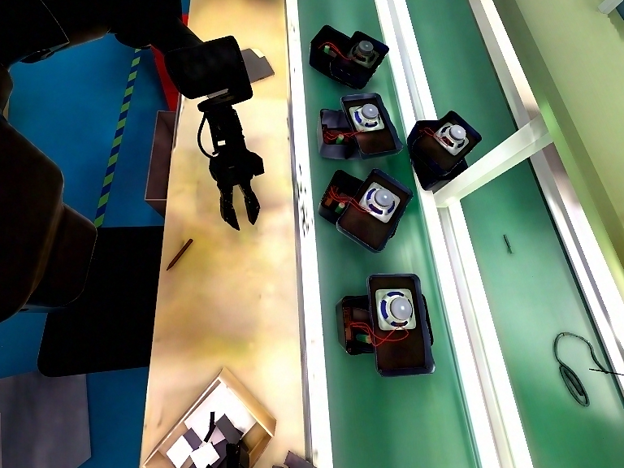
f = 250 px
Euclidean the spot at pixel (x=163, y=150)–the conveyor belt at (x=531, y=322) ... 1.751 metres.
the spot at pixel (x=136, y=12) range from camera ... 0.507 metres.
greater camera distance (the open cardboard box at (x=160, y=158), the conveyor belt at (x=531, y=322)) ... The open cardboard box.
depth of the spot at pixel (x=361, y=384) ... 0.664 metres.
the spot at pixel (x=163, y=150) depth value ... 1.340 metres.
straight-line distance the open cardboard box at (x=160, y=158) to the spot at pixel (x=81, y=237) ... 0.985 metres.
